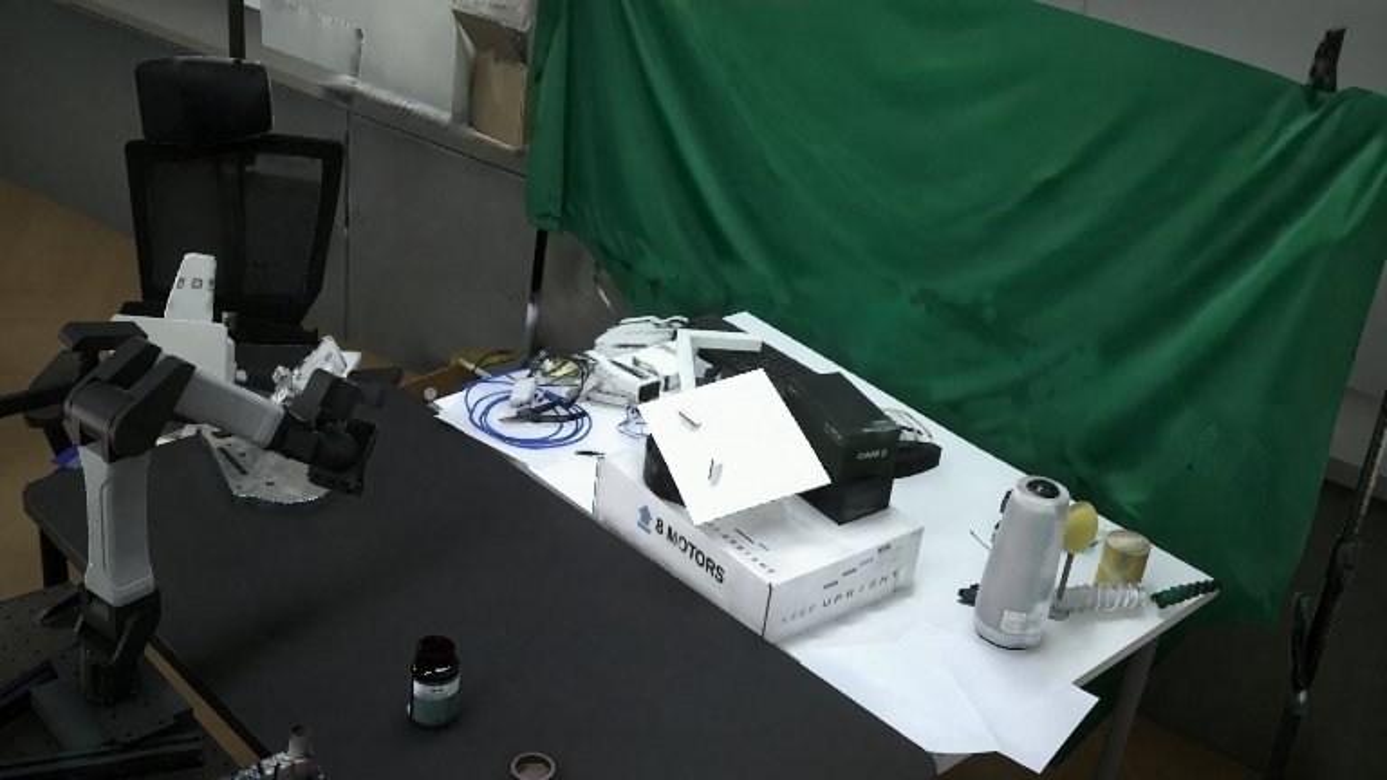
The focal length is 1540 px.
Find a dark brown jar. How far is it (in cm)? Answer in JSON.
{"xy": [428, 710], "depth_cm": 198.0}
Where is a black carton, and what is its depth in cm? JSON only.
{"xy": [833, 416], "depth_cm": 239.6}
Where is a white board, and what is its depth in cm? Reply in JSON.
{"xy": [717, 432], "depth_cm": 242.9}
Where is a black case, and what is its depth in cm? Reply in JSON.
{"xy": [855, 493], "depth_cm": 239.0}
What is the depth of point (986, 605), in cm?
234.5
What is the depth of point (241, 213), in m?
3.297
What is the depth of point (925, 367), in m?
3.066
